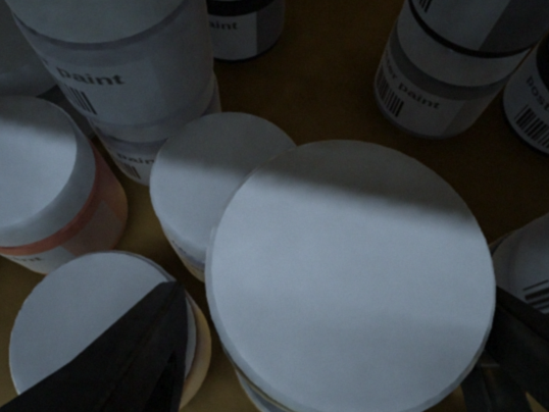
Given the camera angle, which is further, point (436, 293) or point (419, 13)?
point (419, 13)

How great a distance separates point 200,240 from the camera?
5.03 inches

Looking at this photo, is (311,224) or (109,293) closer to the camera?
(311,224)

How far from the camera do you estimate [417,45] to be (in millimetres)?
161

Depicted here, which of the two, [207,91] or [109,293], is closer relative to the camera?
[109,293]

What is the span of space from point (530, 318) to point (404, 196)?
29 mm

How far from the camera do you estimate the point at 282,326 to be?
0.069m

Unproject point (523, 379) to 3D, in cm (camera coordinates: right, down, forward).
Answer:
(3.9, 2.7, 7.4)

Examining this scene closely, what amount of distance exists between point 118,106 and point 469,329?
0.334 feet

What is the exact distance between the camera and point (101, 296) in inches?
4.77

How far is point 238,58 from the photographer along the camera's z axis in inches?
8.14

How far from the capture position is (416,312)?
7.0 centimetres

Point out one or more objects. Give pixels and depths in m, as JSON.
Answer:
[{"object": "paint jar", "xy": [408, 105], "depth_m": 0.184}]

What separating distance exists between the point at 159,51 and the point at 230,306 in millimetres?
71

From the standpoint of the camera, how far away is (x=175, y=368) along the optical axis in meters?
0.088

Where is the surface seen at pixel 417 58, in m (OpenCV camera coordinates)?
(0.051, -0.052, 0.164)

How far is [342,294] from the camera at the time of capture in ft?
0.232

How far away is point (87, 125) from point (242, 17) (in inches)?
3.00
